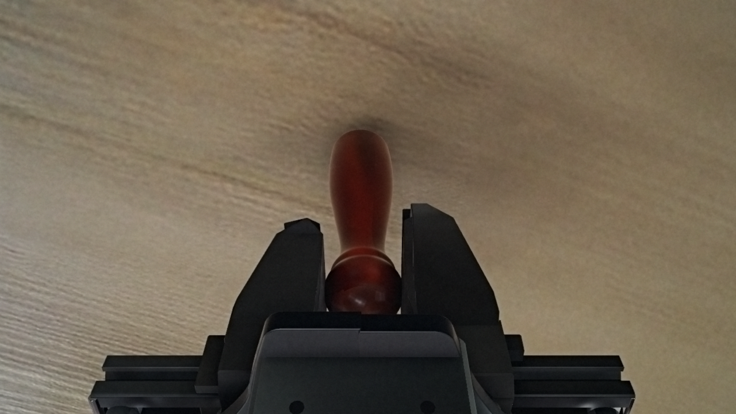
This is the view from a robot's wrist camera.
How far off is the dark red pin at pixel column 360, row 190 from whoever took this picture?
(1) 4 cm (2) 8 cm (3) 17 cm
(3) 17 cm
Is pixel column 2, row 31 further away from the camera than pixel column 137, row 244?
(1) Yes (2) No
(2) No
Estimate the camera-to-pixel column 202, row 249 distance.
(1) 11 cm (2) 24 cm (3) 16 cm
(2) 24 cm
